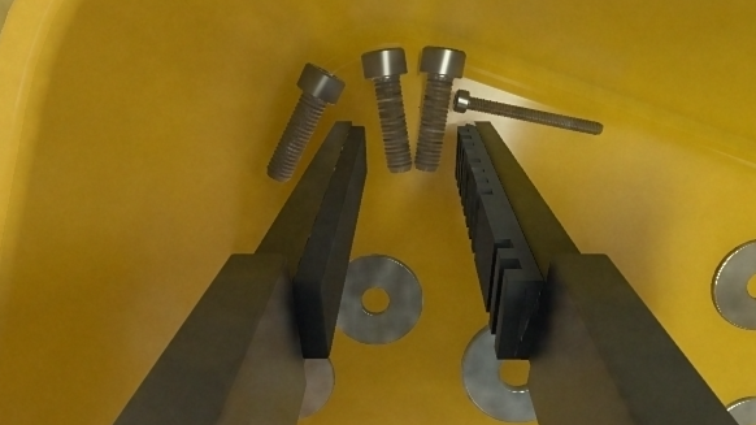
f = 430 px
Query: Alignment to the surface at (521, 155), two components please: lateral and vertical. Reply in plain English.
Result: Relative to where the gripper currently aims, the surface at (521, 155) lies 0.027 metres to the right and 0.005 metres down.
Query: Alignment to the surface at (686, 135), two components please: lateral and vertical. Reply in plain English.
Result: Relative to where the gripper currently aims, the surface at (686, 135) lies 0.066 metres to the right and 0.000 metres up.
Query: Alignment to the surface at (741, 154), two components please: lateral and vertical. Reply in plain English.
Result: Relative to where the gripper currently aims, the surface at (741, 154) lies 0.080 metres to the right and 0.004 metres down.
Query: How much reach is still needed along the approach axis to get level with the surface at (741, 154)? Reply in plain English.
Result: Along the gripper's pointing direction, the surface at (741, 154) lies ahead of the fingertips by 0.007 metres.
